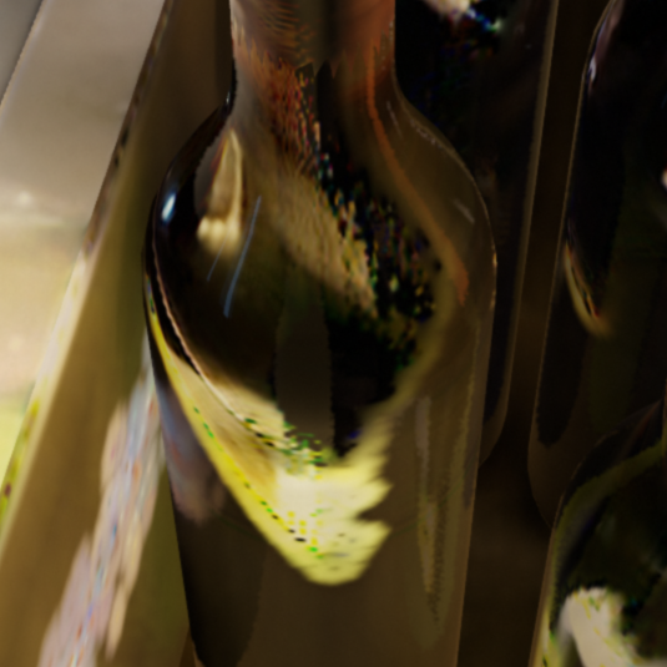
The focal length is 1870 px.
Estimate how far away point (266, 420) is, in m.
0.343
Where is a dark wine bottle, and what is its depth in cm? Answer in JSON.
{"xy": [367, 463], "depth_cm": 35.3}
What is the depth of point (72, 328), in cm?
33.6
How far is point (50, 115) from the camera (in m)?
0.360
